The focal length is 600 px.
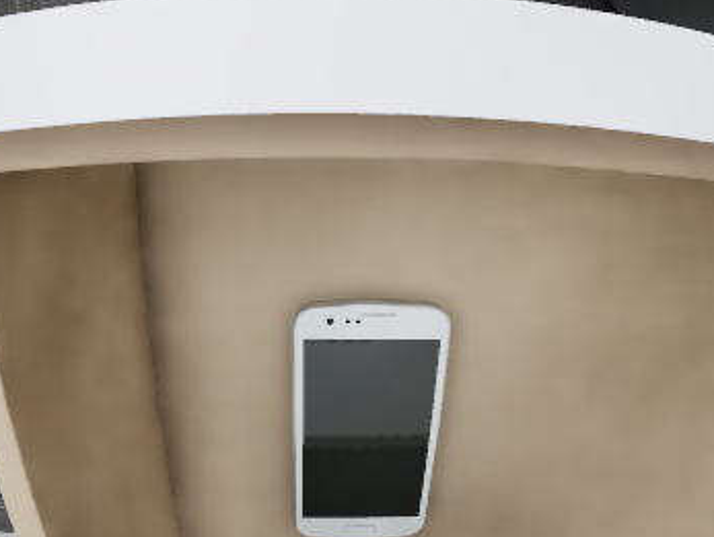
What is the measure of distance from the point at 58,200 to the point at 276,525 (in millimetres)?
208

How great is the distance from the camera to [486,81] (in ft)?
0.244

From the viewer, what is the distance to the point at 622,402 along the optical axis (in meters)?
0.280

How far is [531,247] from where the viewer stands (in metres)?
0.251

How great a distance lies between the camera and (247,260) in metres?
0.244

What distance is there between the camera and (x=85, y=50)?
0.226 feet

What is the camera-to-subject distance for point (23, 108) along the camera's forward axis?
7.0 centimetres

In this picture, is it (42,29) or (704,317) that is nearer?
(42,29)

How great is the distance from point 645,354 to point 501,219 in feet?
0.350

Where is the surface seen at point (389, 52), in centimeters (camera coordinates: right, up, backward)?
(0.4, 2.7, -7.2)

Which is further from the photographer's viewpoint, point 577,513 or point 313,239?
point 577,513

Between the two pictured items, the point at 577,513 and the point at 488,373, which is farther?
the point at 577,513

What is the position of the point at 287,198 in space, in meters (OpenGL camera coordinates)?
(-0.028, 0.028, -0.237)

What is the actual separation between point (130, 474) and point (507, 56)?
0.678 ft

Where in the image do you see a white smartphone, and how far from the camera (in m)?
(357,377), 0.254 m

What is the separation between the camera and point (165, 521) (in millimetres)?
262

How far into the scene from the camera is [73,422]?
0.522 ft
